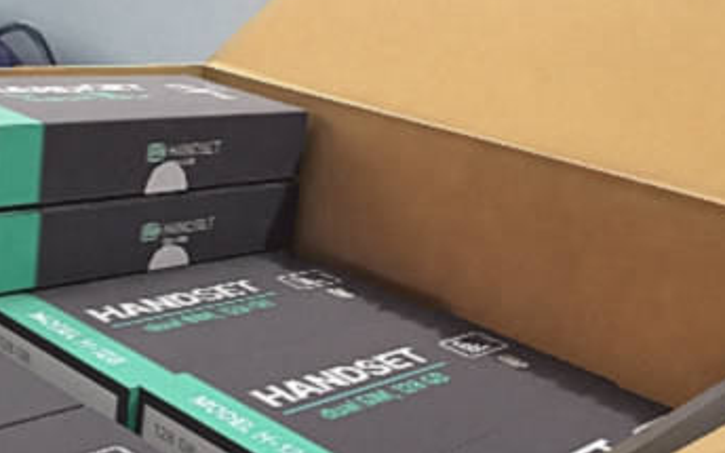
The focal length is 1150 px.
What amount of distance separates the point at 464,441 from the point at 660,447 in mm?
173

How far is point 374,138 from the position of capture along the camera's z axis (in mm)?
615

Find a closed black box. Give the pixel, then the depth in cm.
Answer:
(211, 228), 60.1 cm

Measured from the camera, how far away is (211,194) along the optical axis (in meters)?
0.594

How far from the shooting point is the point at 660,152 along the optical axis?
1.759 feet

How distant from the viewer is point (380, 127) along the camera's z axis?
61.2 centimetres

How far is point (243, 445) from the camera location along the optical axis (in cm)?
41.0

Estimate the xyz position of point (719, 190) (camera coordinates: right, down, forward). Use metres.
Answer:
(0.153, -0.015, 0.509)

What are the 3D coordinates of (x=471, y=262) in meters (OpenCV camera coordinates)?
(0.054, 0.018, 0.580)

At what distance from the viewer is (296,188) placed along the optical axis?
2.110 feet

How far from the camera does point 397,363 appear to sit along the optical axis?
512 millimetres

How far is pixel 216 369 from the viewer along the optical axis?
0.472 m

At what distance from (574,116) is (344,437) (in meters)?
0.222
